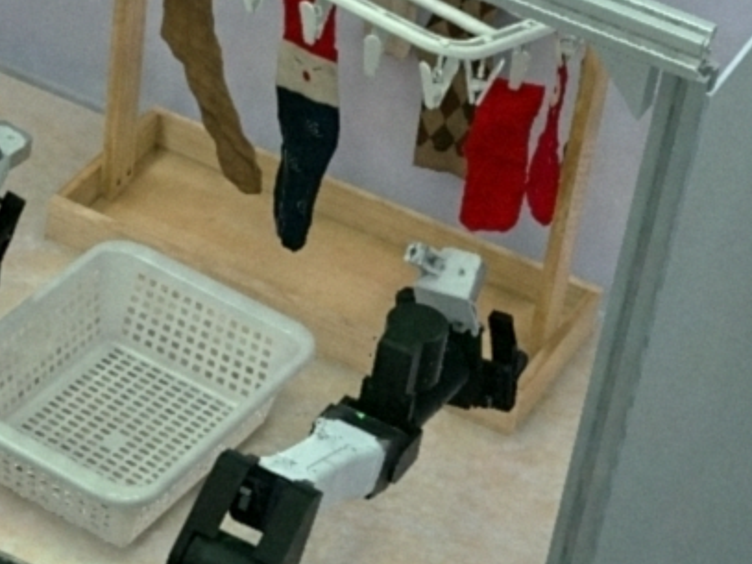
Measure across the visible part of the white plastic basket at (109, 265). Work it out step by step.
Actual size ≈ 31.2 cm
Edge pixels: (1, 484), (221, 284)
Size in the image = √((221 - 1)² + (484 - 284)²) = 297 px
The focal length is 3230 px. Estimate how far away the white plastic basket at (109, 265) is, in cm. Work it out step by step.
Distance = focal length × actual size / size in the image = 3230 × 31.2 / 297 = 339.3 cm
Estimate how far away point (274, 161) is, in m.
3.591
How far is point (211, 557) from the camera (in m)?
2.637
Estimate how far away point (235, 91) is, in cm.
365.0
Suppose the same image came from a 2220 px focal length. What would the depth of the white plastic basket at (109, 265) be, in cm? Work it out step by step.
Distance = focal length × actual size / size in the image = 2220 × 31.2 / 297 = 233.2 cm
